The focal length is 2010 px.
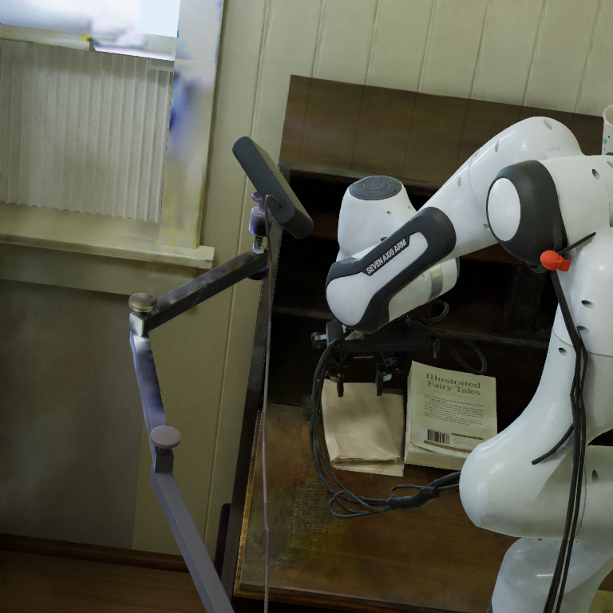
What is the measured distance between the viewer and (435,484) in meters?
2.316

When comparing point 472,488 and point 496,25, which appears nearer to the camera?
point 472,488

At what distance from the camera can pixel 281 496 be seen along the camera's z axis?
8.975 feet

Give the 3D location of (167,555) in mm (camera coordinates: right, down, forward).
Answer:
(-258, 463, 3732)

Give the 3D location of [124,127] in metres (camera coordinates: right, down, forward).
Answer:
(-0.298, -0.293, 3.286)

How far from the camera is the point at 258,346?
286.4 centimetres

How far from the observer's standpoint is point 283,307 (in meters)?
3.046

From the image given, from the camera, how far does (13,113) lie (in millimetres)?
3280

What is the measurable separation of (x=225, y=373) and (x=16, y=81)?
2.062 ft

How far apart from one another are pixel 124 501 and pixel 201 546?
1544 mm

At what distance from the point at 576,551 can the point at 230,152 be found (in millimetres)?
1167

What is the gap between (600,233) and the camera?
2.174 m

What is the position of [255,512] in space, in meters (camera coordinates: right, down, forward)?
(-0.069, 0.277, 2.709)

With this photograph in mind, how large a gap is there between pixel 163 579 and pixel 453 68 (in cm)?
116.0

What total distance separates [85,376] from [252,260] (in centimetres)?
104.8

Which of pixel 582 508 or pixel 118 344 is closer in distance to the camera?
pixel 582 508

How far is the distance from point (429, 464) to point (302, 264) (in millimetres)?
492

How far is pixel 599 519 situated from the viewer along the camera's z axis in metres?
2.234

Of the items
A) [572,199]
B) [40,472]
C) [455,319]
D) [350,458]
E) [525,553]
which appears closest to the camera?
[572,199]

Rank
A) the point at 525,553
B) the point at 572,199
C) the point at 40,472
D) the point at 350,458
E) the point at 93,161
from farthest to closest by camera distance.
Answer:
the point at 40,472, the point at 93,161, the point at 350,458, the point at 525,553, the point at 572,199

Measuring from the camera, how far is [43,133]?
329.7 centimetres

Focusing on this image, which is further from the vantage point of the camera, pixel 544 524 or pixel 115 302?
pixel 115 302

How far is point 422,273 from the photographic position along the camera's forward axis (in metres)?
2.431
